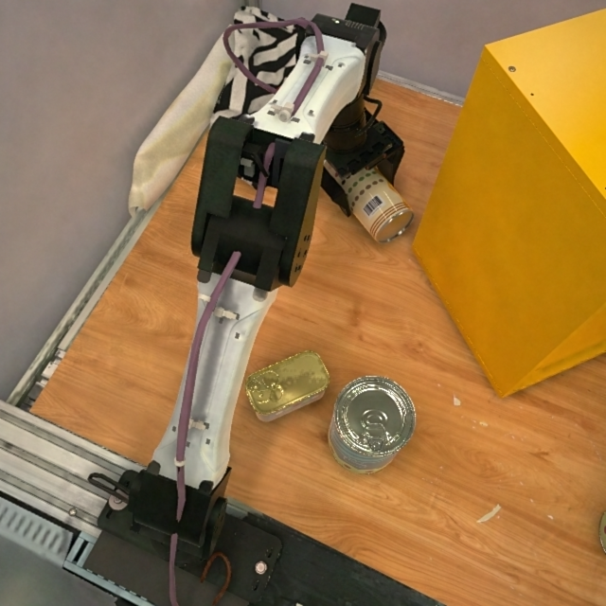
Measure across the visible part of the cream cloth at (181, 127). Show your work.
Real span ≈ 6.6 cm
Edge pixels: (162, 115), (198, 139)
Span in pixels = sqrt((198 - 162)^2 + (139 - 115)^2) = 43 px
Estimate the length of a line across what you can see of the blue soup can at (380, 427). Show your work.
Real span ≈ 8.5 cm
Edge pixels: (332, 416), (411, 434)
Span in pixels = sqrt((411 - 332)^2 + (434 - 416)^2) = 81 px
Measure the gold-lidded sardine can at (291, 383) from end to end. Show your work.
Real span ≈ 9.8 cm
Edge pixels: (250, 402), (325, 368)
Span in pixels = sqrt((325 - 250)^2 + (402 - 368)^2) = 82 px
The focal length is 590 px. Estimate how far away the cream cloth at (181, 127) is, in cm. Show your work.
Distance from the camera = focal length * real span / span in pixels = 590 * 6.6 / 43 = 90.6 cm
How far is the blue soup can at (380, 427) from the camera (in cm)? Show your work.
Distance from the camera = focal length * real span / span in pixels = 590 * 8.5 / 81 = 61.9 cm
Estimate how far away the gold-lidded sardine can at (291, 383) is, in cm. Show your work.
Distance from the camera = focal length * real span / span in pixels = 590 * 9.8 / 82 = 70.5 cm
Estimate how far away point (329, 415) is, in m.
0.73
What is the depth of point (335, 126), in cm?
70.9
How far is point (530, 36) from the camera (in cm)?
53.4
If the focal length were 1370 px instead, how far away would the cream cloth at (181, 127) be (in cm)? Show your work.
Distance from the camera = focal length * real span / span in pixels = 1370 * 6.6 / 43 = 210.3 cm
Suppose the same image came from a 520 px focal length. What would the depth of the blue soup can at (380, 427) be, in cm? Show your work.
Distance from the camera = focal length * real span / span in pixels = 520 * 8.5 / 81 = 54.6 cm
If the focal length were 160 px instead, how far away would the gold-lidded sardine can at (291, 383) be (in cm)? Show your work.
Distance from the camera = focal length * real span / span in pixels = 160 * 9.8 / 82 = 19.1 cm
